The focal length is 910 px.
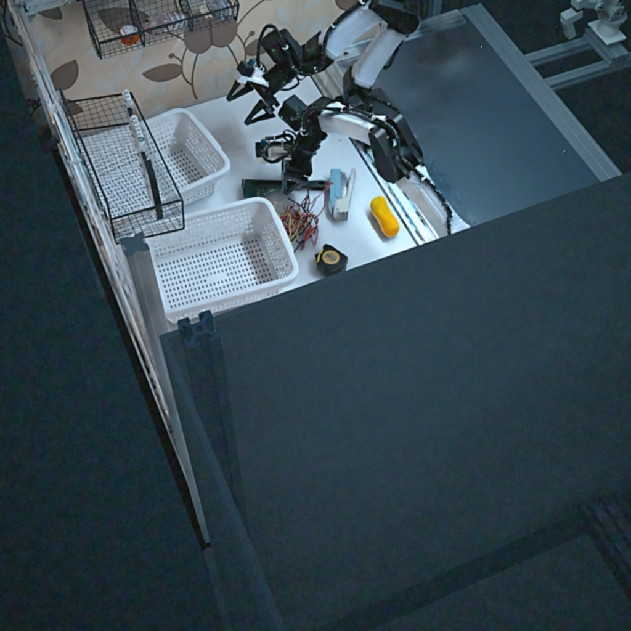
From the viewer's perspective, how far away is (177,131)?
239.3cm

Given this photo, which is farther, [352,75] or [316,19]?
[316,19]

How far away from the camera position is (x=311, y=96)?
2.544 meters

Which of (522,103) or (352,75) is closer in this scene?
(352,75)

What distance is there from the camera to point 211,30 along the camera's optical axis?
244.0 centimetres

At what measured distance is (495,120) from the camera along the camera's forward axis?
2.495 meters

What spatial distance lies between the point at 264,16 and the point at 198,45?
197 mm

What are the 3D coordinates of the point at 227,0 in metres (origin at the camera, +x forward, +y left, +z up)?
(2.264, 0.218, 0.781)

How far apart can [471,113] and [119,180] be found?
0.969m

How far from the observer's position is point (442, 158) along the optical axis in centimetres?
241.5

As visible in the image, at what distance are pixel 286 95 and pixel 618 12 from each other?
3.116 ft

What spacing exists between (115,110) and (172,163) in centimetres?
27.5

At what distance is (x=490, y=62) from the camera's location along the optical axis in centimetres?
262.5

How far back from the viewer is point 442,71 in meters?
2.601

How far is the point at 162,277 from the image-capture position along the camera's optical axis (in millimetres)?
2182

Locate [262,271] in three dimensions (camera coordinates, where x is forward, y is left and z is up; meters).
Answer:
(2.195, 0.128, 0.106)

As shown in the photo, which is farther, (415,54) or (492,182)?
(415,54)
